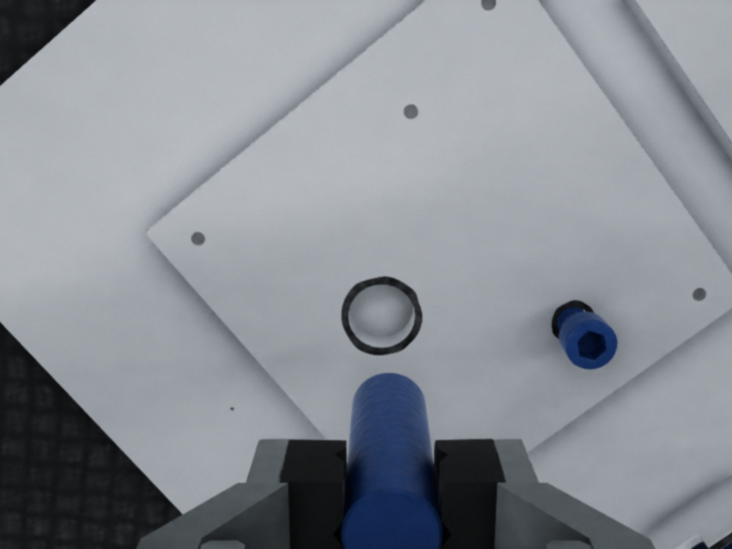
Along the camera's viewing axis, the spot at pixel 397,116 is 19.7 cm out.
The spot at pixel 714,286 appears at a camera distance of 20.6 cm.
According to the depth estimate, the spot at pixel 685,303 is 20.8 cm from the camera.
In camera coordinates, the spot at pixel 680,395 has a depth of 22.3 cm.
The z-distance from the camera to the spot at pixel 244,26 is 20.0 cm.
